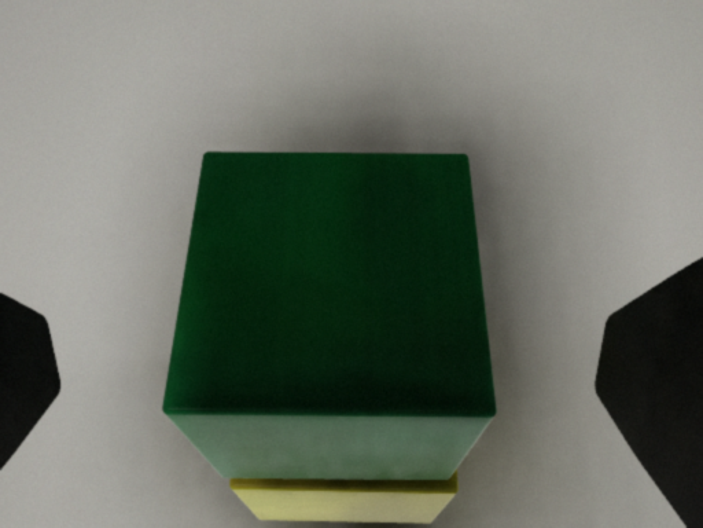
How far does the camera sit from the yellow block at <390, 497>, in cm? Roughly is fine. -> Approx. 14 cm.
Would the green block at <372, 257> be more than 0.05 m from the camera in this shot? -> Yes.
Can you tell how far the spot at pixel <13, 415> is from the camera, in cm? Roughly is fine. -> Approx. 7 cm.
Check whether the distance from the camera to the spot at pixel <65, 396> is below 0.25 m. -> Yes.
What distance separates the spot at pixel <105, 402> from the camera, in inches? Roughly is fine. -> Approx. 8 in.
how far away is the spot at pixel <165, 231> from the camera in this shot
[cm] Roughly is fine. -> Approx. 23 cm.
